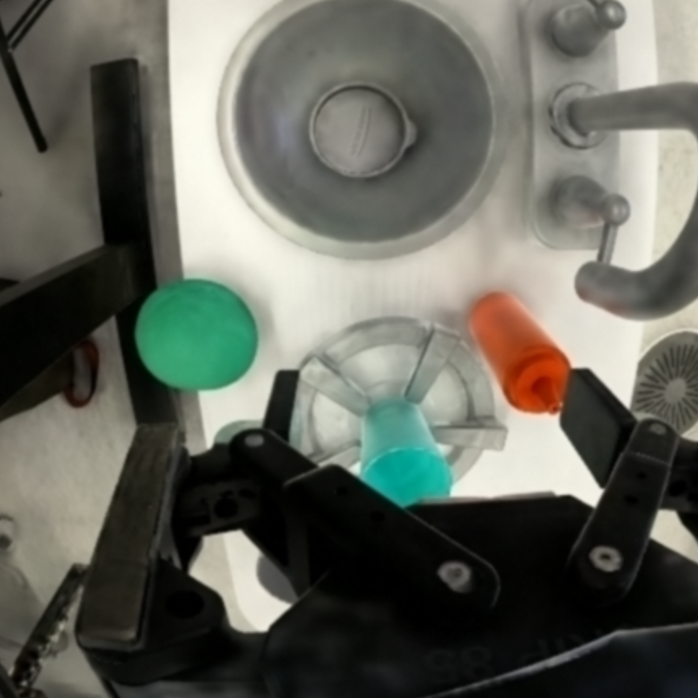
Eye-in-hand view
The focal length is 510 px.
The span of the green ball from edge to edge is 3 inches.
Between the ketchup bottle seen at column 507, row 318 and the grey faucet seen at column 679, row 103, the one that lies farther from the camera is the ketchup bottle.
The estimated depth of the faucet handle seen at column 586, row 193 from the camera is 9 inches.
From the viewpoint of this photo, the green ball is 10 inches away.
